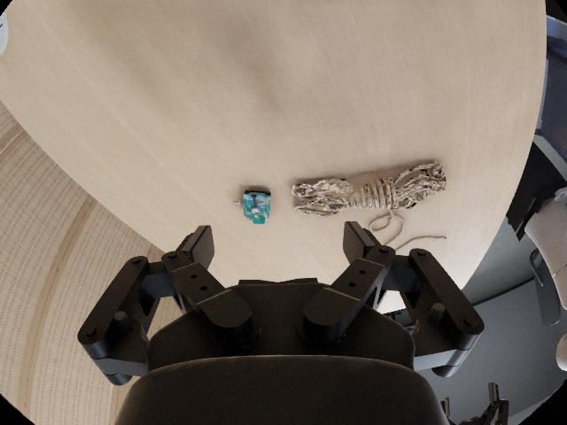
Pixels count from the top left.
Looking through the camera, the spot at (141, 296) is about 10 cm away.
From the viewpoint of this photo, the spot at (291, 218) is 35 cm away.
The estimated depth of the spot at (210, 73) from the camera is 19 cm.
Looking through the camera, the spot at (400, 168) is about 27 cm away.
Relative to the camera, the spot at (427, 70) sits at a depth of 17 cm.
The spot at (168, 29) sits 15 cm from the camera.
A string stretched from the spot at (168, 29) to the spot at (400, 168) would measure 29 cm.
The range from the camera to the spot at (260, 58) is 18 cm.
